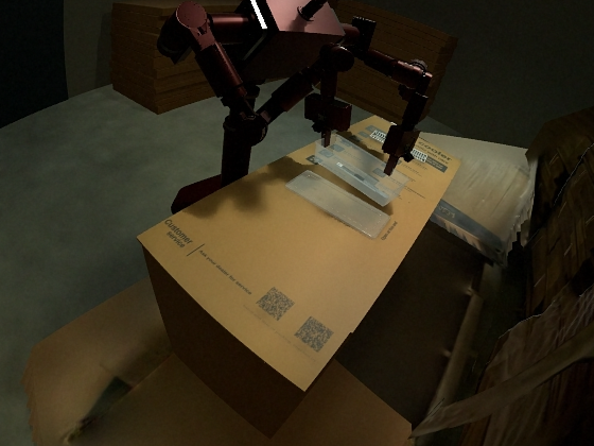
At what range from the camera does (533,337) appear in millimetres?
1056

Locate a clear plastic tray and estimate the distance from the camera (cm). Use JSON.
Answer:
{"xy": [345, 163], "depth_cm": 87.9}

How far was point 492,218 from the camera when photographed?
75.52 inches

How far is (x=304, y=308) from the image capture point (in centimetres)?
60.9

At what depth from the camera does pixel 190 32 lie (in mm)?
637

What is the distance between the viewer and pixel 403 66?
73.8 centimetres

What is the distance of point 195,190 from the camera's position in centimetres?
166.6

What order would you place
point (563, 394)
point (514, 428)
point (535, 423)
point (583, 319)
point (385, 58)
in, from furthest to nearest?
1. point (385, 58)
2. point (583, 319)
3. point (514, 428)
4. point (535, 423)
5. point (563, 394)

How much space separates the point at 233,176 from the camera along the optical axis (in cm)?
141.7

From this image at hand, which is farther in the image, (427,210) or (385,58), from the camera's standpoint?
(385,58)

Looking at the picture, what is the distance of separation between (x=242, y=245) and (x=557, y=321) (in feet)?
4.319

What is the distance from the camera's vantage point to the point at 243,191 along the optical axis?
0.834 meters

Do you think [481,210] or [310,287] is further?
[481,210]

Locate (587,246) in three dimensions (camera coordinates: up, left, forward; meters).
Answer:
(-0.113, -1.366, 1.059)

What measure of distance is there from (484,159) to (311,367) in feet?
7.864

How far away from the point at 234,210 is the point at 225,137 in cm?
64.8

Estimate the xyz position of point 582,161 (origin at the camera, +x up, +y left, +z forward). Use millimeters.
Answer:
(407, -1830, 1438)

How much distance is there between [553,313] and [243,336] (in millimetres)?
1425

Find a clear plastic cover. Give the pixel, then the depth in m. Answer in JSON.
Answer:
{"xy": [359, 211], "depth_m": 0.860}
